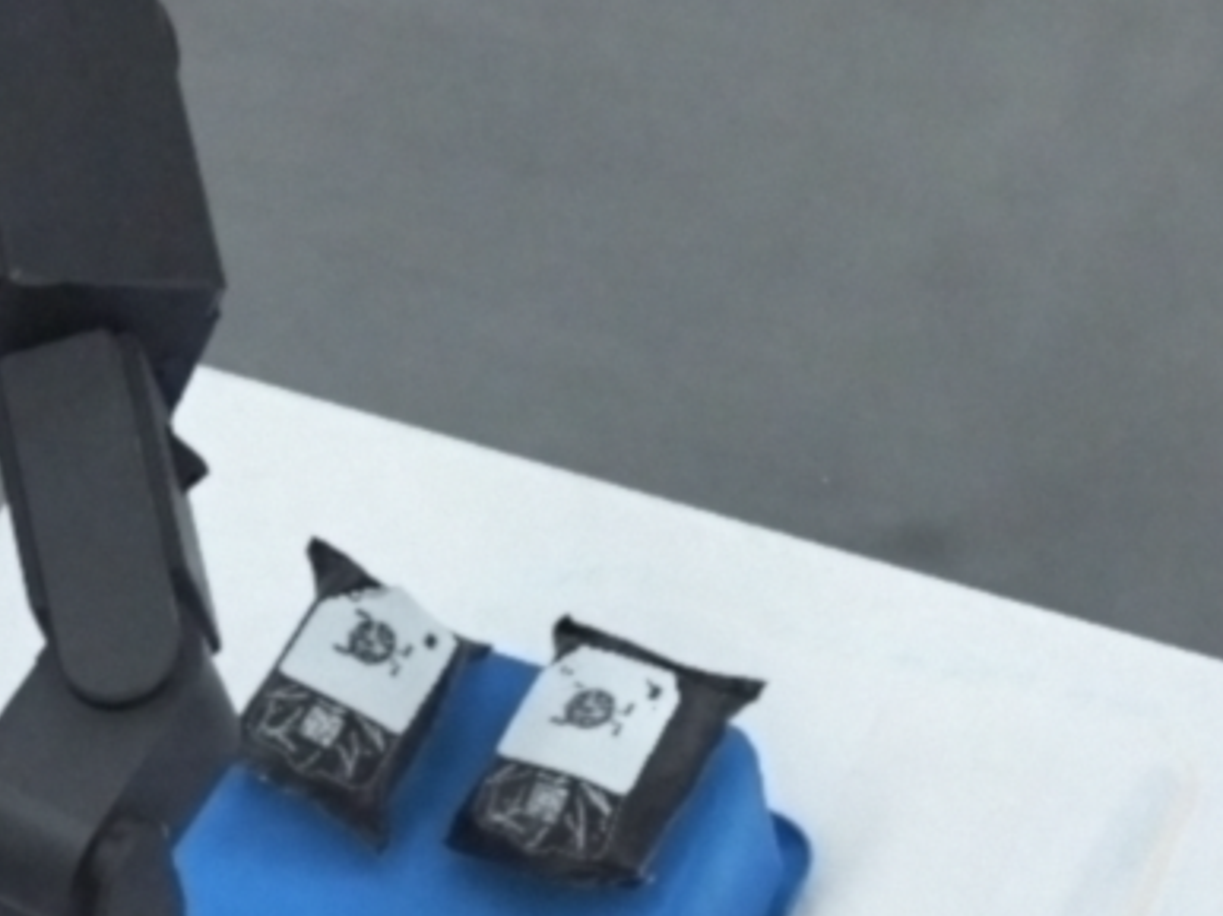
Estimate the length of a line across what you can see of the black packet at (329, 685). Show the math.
Actual size ≈ 6.7 cm
Endpoints: (276, 657), (429, 738)
Size in the image = √((429 − 276)² + (738 − 657)²) = 173 px
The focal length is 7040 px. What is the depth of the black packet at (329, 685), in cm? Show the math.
Depth = focal length × actual size / size in the image = 7040 × 6.7 / 173 = 272.6 cm
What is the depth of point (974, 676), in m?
2.882
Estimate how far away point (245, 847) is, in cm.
269.3
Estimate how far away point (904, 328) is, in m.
4.157
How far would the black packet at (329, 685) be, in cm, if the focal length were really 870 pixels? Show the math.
Depth = focal length × actual size / size in the image = 870 × 6.7 / 173 = 33.7 cm
